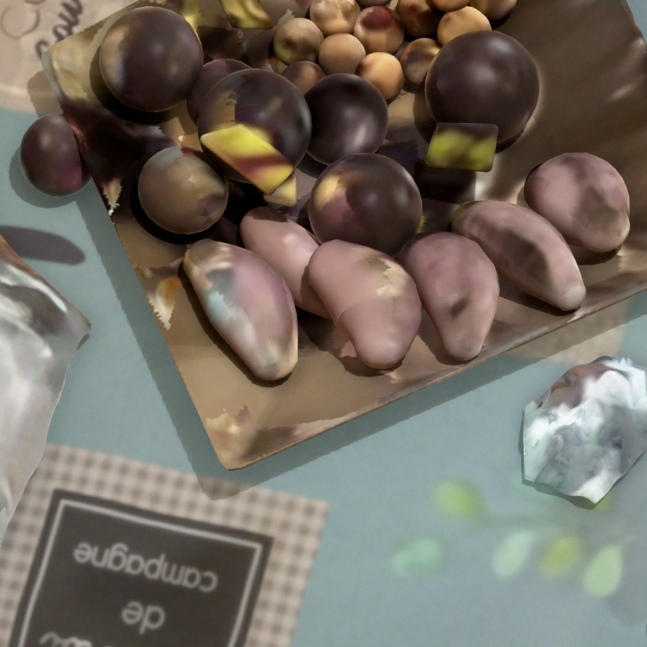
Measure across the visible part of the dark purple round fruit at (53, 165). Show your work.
True size ≈ 4.4 cm
Endpoints: (35, 120), (66, 196)
Size in pixels = sqrt((66 - 35)^2 + (196 - 120)^2) = 82 px
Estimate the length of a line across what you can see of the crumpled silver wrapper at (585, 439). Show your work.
True size ≈ 6.7 cm
Endpoints: (585, 363), (585, 497)
Size in pixels = 497 - 363 = 134 px
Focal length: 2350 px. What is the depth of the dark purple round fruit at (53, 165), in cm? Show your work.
Depth = focal length * true size / size in pixels = 2350 * 4.4 / 82 = 126.1 cm
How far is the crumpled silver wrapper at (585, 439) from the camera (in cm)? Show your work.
Depth = focal length * true size / size in pixels = 2350 * 6.7 / 134 = 117.5 cm
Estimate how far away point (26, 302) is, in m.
1.22
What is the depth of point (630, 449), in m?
1.16
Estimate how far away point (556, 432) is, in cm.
116.6
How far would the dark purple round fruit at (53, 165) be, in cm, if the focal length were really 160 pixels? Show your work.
Depth = focal length * true size / size in pixels = 160 * 4.4 / 82 = 8.6 cm
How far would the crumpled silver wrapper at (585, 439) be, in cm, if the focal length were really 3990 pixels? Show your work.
Depth = focal length * true size / size in pixels = 3990 * 6.7 / 134 = 199.5 cm
